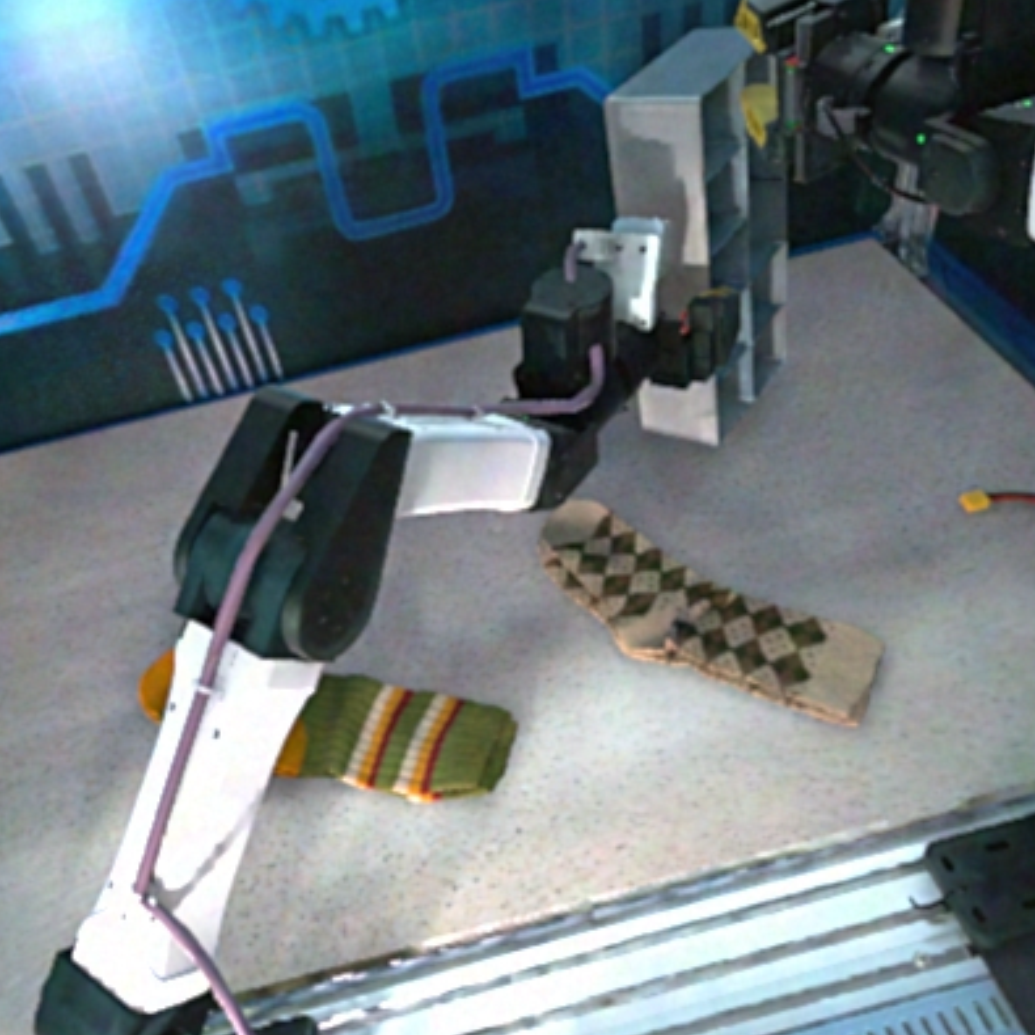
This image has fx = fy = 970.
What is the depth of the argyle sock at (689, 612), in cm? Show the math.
Actual size ≈ 29.1 cm
Endpoints: (545, 544), (861, 694)
Apparent size = √((861 - 545)² + (694 - 544)²) = 350 px
Depth = focal length · actual size / apparent size = 970 · 29.1 / 350 = 80.6 cm
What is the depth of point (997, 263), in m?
1.063
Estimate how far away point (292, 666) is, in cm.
49.2
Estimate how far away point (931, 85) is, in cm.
52.5
